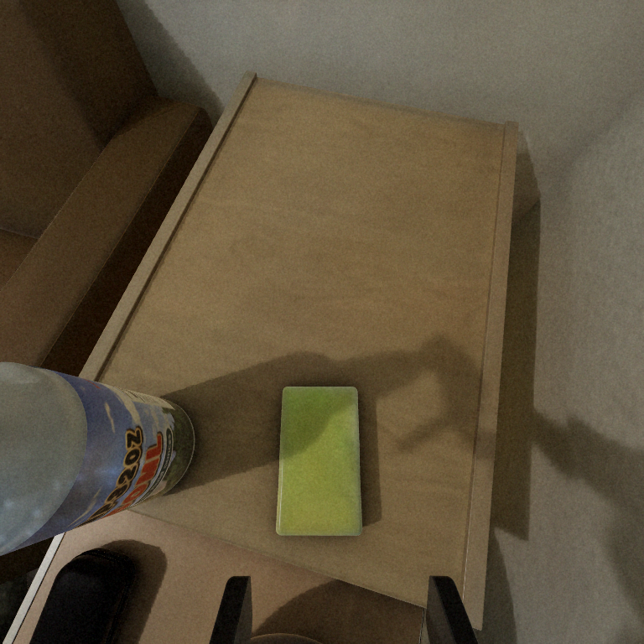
Is the fingertip distance to the black elongated case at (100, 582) shorter than 0.5 metres? (yes/no) Yes.
Distance and direction, both horizontal and vertical, from the gripper's aim to the spot at (449, 165) (m)? Right by 0.157 metres, up by 0.230 metres.
displacement to the spot at (295, 321), fingertip origin, gripper axes
Use m. Left by 0.033 metres, up by 0.047 metres, forward by 0.232 metres.
Determine the axial distance between the fingertips and the spot at (319, 476). Use m. 0.138 metres.
Determine the axial distance between the fingertips and the spot at (449, 165). Use m. 0.345 metres.
For the spot at (319, 476), what's the left/right correction for the gripper (m)? Left by 0.008 metres.
